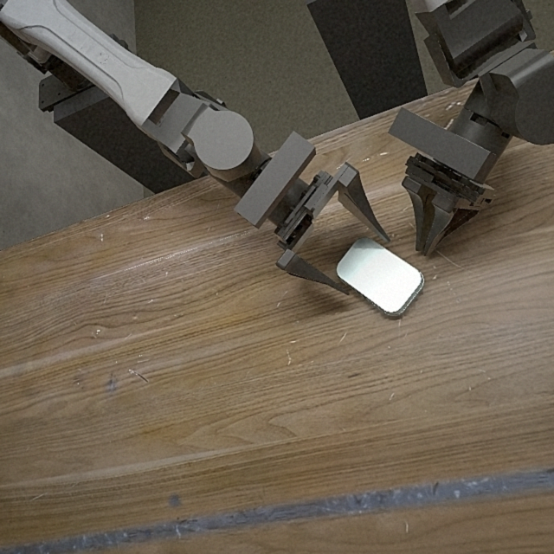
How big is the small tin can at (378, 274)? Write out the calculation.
Real size ≈ 9.8 cm
Endpoints: (347, 251), (413, 300)
Size in the image = √((413 - 347)² + (300 - 251)²) = 82 px
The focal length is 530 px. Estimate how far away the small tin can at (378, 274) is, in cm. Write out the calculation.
Distance from the camera = focal length · real size / size in the image = 530 · 9.8 / 82 = 63.3 cm
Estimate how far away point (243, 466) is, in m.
0.633
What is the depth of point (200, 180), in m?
0.785
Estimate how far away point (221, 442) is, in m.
0.653
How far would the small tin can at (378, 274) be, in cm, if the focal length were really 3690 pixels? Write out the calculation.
Distance from the camera = focal length · real size / size in the image = 3690 · 9.8 / 82 = 441.0 cm
